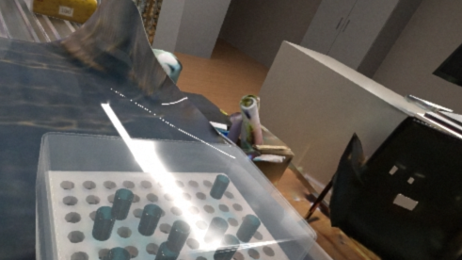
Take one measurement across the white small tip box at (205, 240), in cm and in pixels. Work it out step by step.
Actual size ≈ 12.1 cm
Edge pixels: (35, 240), (316, 240)
Size in pixels = 316 - 35 = 281 px
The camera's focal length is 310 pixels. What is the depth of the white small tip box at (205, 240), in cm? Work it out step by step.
Distance = focal length × actual size / size in pixels = 310 × 12.1 / 281 = 13.3 cm
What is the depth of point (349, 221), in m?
1.402
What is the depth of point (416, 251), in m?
1.153
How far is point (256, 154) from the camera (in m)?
1.444
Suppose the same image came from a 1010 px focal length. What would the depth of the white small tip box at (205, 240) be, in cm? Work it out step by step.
Distance = focal length × actual size / size in pixels = 1010 × 12.1 / 281 = 43.5 cm
